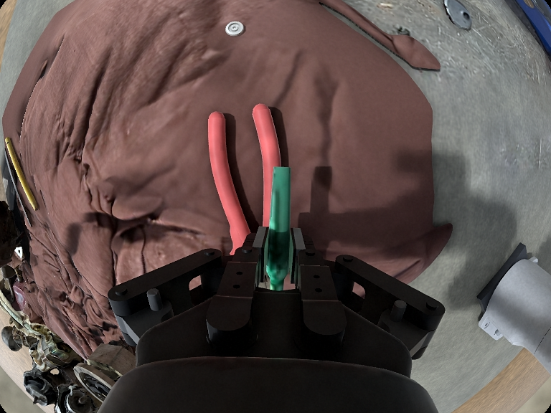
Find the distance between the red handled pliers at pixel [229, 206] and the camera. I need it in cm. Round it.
18

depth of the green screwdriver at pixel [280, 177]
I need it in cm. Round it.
14

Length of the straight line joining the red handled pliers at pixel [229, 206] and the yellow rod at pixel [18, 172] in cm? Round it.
38

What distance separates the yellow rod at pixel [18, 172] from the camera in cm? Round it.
21

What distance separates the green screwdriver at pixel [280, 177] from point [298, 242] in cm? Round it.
4

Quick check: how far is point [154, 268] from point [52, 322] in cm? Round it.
41

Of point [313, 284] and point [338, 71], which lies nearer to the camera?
point [313, 284]

